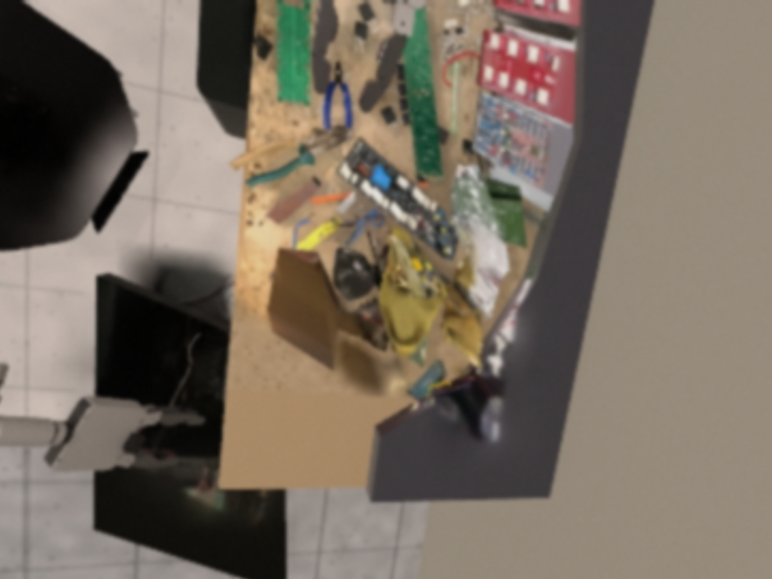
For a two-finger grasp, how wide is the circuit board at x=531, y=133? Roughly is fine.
approximately 5 in

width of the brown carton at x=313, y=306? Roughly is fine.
approximately 5 in

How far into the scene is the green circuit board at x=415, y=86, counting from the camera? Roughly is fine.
approximately 32 in

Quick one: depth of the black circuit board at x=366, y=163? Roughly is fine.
approximately 33 in

